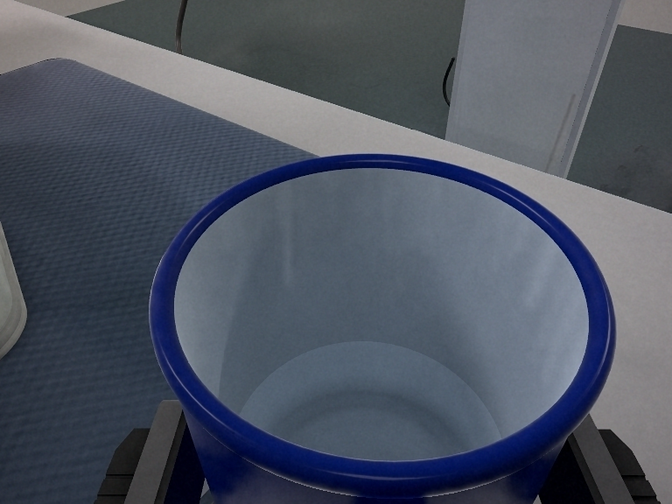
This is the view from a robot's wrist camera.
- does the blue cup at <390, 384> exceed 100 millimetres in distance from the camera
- yes
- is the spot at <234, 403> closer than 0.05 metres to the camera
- no
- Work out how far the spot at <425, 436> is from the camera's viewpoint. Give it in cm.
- around 15.6 centimetres
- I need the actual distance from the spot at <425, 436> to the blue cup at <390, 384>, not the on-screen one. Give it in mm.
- around 18 millimetres
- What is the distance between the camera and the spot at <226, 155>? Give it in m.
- around 0.356 metres
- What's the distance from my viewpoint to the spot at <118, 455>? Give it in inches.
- around 4.0 inches
